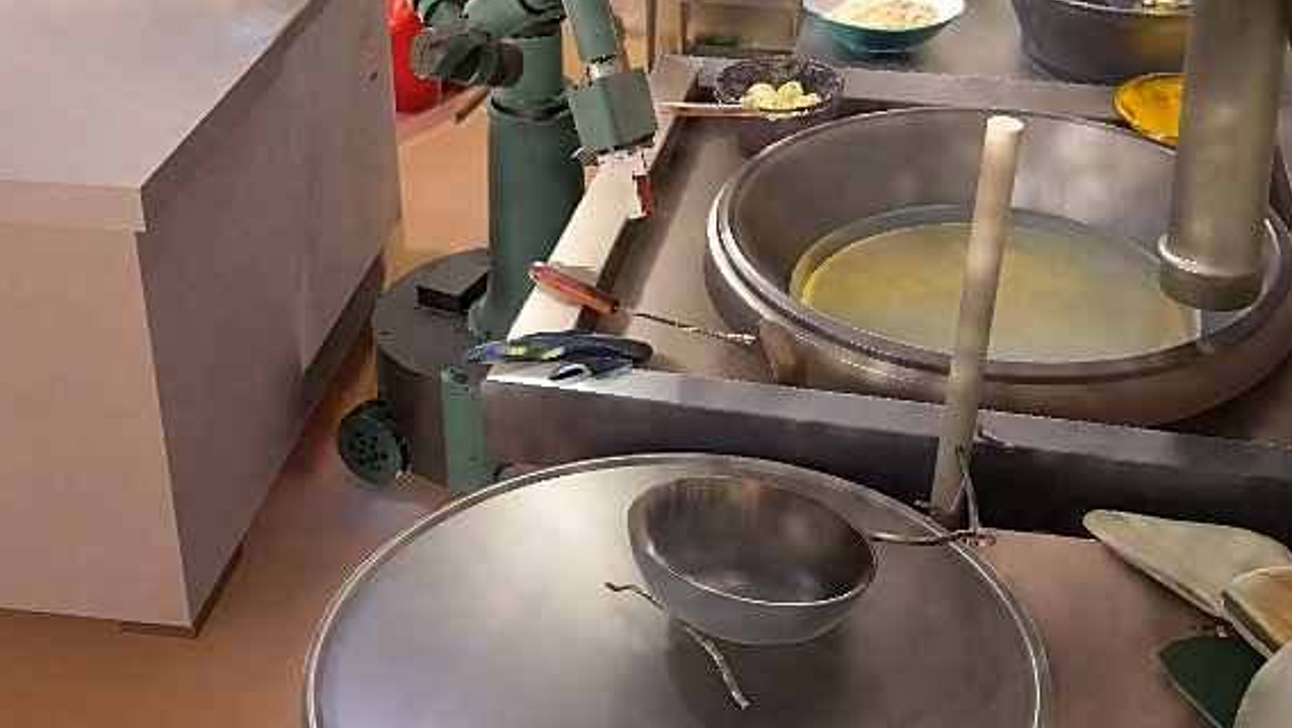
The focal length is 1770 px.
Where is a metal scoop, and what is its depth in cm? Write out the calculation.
Location: (701, 563)
Edge pixels: (635, 559), (877, 559)
Size in the image = 877 - 635 = 242 px
Real size ≈ 21.4 cm
Depth = focal length * real size / size in the image = 1770 * 21.4 / 242 = 156.5 cm
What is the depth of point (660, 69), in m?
2.57
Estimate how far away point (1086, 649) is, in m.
1.51
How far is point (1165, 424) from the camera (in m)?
1.85
